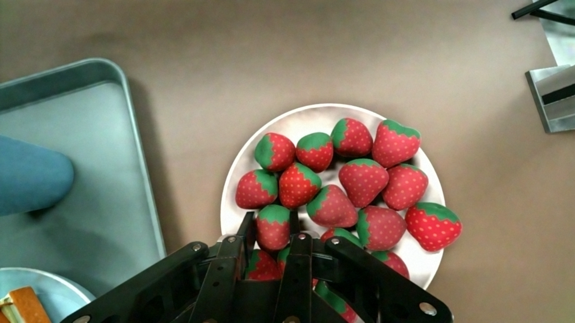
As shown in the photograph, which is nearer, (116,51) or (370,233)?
(370,233)

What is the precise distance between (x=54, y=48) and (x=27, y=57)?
2.9 cm

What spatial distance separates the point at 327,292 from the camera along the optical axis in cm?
14.2

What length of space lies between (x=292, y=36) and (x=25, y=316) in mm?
321

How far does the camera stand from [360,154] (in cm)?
16.4

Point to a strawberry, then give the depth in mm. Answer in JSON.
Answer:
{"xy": [274, 224], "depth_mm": 141}

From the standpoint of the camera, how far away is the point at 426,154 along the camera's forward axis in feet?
0.616

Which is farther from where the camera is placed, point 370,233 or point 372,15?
point 372,15

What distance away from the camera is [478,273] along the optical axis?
17.3 cm

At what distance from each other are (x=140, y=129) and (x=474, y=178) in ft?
1.061

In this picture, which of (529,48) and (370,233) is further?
(529,48)

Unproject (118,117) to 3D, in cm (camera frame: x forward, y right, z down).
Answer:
(19.2, -16.5, -4.3)

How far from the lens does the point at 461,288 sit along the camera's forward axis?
17.1 centimetres

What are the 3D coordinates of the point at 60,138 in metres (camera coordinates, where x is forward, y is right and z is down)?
(0.190, -0.219, -0.022)

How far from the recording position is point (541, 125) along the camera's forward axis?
19.1 cm

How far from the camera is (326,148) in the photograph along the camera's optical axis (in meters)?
0.154

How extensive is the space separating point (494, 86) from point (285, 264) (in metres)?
0.264

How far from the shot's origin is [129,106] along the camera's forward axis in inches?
6.88
